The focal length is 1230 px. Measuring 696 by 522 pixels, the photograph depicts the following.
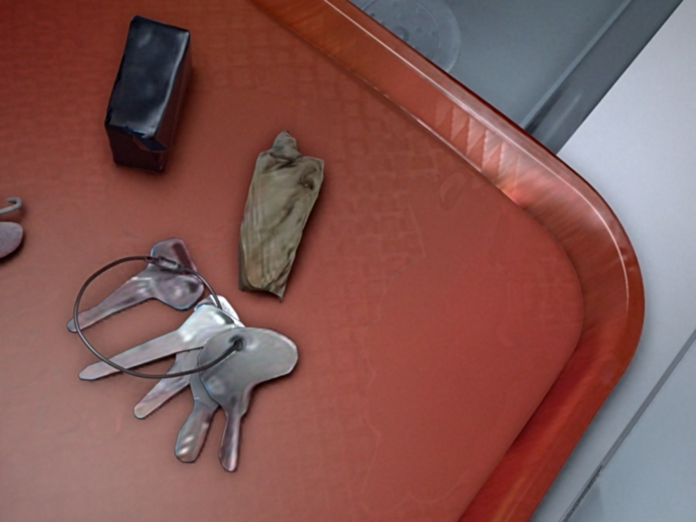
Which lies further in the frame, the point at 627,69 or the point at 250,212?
the point at 627,69

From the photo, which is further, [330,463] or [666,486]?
[666,486]

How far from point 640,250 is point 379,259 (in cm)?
11.0

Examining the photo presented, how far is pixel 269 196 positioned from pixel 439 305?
0.077 meters

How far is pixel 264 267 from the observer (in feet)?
1.445

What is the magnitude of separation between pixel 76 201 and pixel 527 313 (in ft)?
0.573

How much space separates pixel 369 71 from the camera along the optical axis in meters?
0.485

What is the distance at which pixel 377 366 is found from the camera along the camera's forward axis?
17.77 inches

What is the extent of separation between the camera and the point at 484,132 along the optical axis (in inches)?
18.78

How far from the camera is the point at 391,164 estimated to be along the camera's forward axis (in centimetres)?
47.8

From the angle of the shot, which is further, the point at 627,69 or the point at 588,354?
the point at 627,69

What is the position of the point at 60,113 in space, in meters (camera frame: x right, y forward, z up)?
(-0.108, 0.461, 0.055)

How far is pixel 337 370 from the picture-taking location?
44.8 centimetres

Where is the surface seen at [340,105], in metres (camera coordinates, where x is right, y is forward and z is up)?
(-0.003, 0.483, 0.061)

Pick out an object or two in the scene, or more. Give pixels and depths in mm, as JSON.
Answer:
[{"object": "black box-shaped pouch", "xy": [150, 131], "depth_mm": 424}]

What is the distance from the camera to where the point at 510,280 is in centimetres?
47.2

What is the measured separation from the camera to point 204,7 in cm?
48.6

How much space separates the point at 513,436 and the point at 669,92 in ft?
0.556
